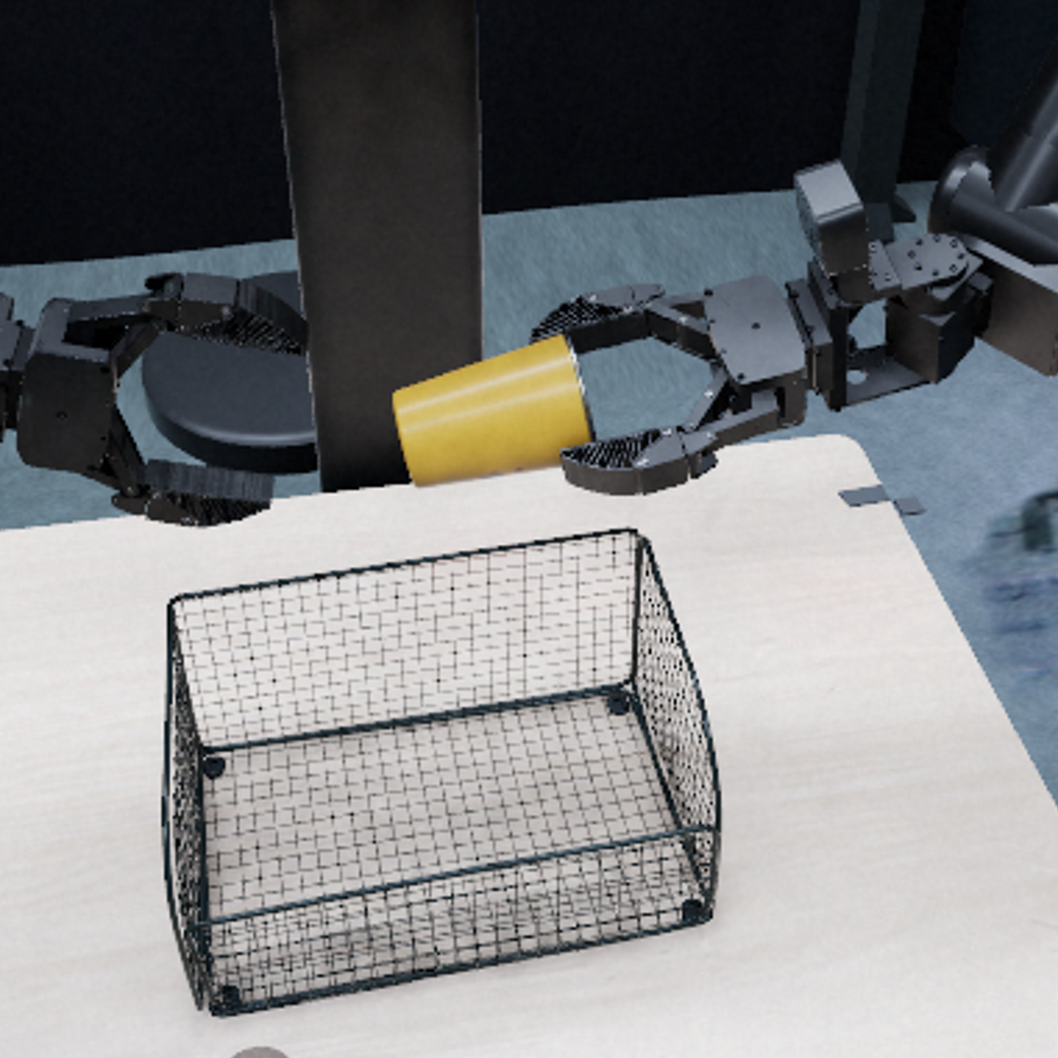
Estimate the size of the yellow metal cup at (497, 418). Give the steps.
Actual size ≈ 11.1 cm
Endpoints: (404, 450), (584, 390)
Apparent size = √((584 − 404)² + (450 − 390)²) = 190 px
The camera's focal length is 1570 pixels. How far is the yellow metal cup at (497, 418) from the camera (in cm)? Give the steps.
Distance from the camera = focal length × actual size ÷ apparent size = 1570 × 11.1 ÷ 190 = 91.7 cm
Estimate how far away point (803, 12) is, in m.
2.776
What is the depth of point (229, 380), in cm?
178.5
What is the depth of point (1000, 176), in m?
0.964
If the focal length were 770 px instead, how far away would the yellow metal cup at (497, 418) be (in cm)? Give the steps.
Distance from the camera = focal length × actual size ÷ apparent size = 770 × 11.1 ÷ 190 = 45.0 cm
